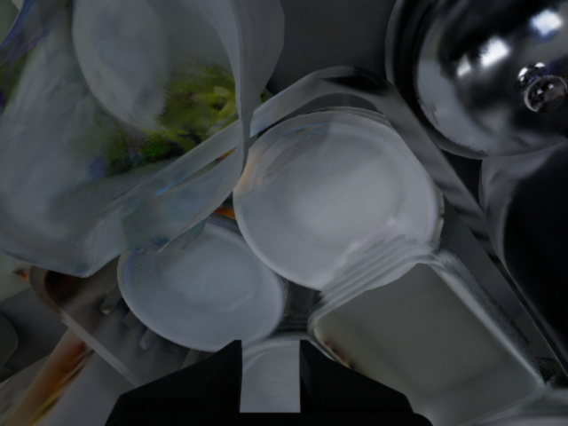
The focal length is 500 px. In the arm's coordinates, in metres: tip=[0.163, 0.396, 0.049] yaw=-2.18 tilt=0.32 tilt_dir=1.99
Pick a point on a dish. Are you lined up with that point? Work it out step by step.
Dish: pixel (331, 199)
Spot straight below the gripper: (294, 260)
Gap right in the image ≈ 0.017 m
Gap up in the image ≈ 0.044 m
Image right, in the arm's axes = (cos(yaw), sin(yaw)) = (cos(-2.18), sin(-2.18)) = (-0.572, -0.820)
Image up, in the arm's axes = (-sin(yaw), cos(yaw)) = (0.820, -0.572)
Move = gap right × image right + gap up × image up = 0.017 × (-0.572, -0.820) + 0.044 × (0.820, -0.572) = (0.026, -0.039) m
Target = tip + move = (0.163, 0.396) + (0.026, -0.039) = (0.189, 0.357) m
Distance to move = √(0.026² + (-0.039)²) = 0.047 m
Lined up (within 0.02 m)? 0.047 ≥ 0.02, so no
